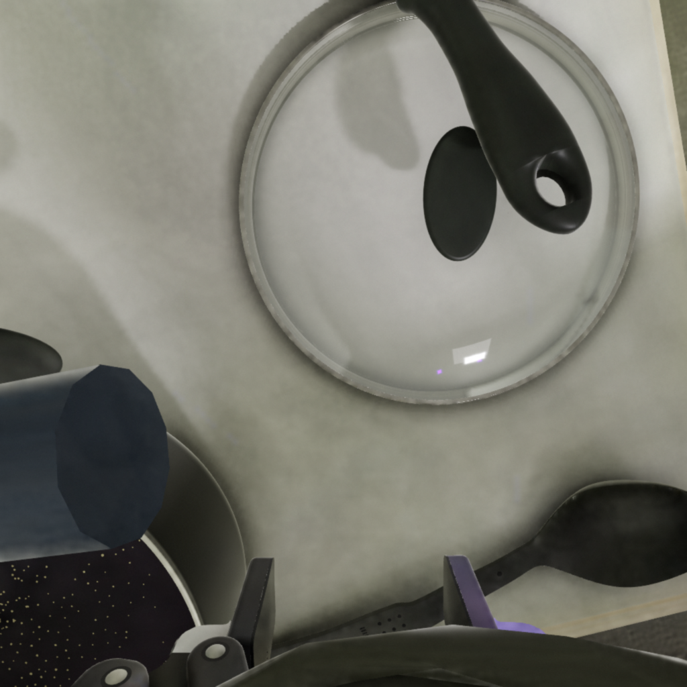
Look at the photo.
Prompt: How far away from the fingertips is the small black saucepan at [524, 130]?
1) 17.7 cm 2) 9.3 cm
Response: 1

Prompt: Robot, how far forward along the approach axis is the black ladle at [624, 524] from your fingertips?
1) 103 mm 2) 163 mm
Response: 2

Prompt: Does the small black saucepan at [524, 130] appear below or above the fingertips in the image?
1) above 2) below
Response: 1

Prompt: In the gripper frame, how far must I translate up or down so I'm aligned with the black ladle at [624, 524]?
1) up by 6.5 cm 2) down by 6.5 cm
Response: 2

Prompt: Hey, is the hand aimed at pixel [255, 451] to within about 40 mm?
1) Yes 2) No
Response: 2

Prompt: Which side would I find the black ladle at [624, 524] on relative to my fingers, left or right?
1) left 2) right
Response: 2

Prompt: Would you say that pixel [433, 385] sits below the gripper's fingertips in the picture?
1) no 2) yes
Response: 1

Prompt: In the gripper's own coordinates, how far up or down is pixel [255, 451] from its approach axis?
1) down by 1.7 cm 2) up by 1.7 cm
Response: 1

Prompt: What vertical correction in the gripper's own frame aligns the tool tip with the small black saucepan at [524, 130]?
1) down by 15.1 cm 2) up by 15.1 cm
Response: 2

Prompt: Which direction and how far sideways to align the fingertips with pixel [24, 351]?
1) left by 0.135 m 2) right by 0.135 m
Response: 1

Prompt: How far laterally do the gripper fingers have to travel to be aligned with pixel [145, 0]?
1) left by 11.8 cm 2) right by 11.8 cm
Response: 1

